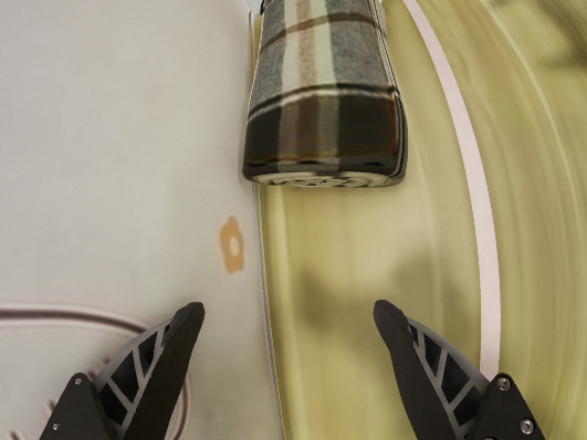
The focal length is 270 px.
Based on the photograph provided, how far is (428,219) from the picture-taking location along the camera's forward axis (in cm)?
20.3

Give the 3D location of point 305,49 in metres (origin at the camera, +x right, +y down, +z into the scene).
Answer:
(0.009, -0.134, 0.182)

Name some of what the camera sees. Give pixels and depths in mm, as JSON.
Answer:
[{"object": "pink ribbon", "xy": [458, 102], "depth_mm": 195}]

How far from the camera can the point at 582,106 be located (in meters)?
0.135

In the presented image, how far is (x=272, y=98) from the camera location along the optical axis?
0.191m

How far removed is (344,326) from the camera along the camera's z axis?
8.78 inches

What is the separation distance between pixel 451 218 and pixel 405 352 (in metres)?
0.147

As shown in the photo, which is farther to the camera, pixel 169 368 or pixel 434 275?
pixel 434 275

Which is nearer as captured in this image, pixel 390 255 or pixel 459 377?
pixel 459 377

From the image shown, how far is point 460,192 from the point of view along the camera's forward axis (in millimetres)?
193

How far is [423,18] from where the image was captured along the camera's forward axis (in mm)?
212

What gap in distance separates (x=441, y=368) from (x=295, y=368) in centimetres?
19.8

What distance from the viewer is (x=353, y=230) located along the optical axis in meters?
0.230

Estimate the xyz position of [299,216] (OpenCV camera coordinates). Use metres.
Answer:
(0.005, -0.004, 0.254)

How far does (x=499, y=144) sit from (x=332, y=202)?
0.534ft

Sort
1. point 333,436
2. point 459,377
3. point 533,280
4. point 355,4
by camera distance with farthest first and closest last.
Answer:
point 333,436 → point 355,4 → point 533,280 → point 459,377

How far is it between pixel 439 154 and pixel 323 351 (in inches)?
8.02

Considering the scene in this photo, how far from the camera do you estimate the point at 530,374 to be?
142 mm
